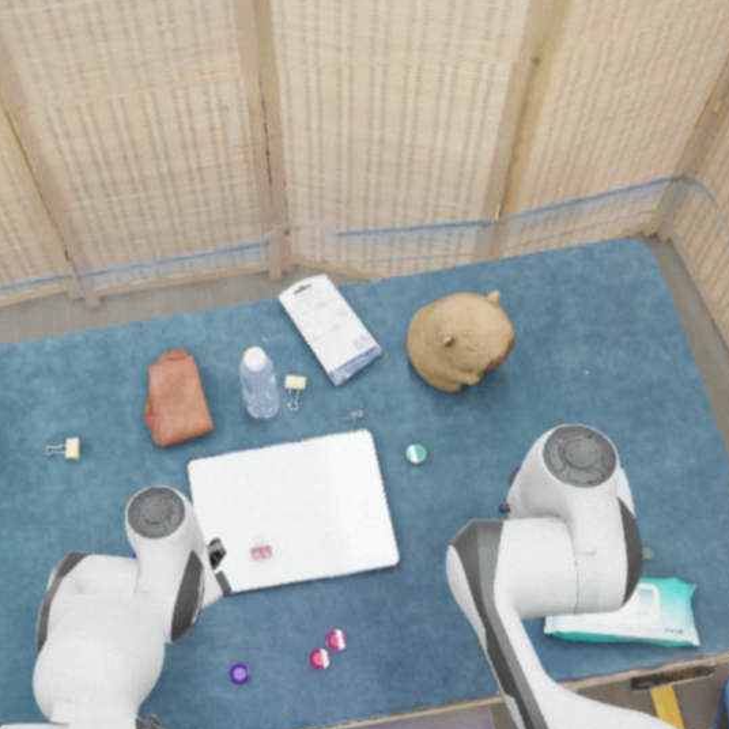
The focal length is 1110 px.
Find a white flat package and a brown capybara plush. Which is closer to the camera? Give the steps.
White flat package: pixel (343, 359), depth ≈ 182.2 cm
Brown capybara plush: pixel (478, 325), depth ≈ 164.7 cm
Comparison: 164.7 < 182.2
Closer to the camera: brown capybara plush
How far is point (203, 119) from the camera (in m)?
2.188
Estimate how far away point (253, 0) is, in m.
1.948
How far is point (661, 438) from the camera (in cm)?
173.6
